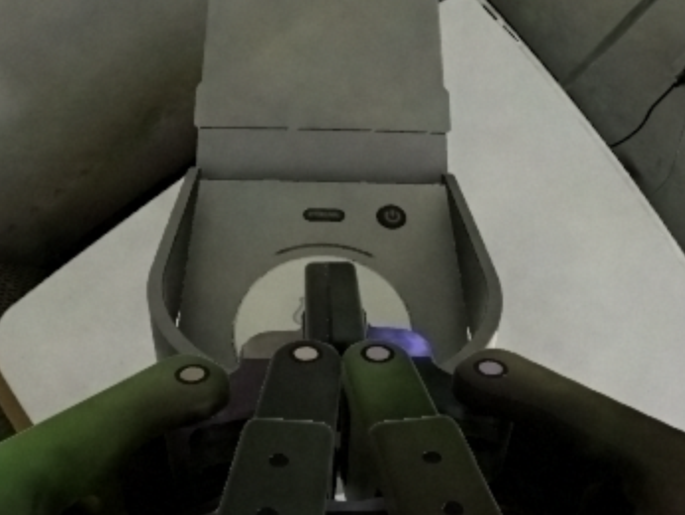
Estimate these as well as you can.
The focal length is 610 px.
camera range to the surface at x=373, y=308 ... 0.212 metres.
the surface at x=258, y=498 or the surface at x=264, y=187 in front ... The surface at x=258, y=498.
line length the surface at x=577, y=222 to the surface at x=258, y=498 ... 0.559 metres.
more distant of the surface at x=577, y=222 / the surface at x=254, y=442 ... The surface at x=577, y=222.
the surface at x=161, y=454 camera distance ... 0.103 metres.
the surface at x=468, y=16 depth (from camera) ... 0.586 metres.
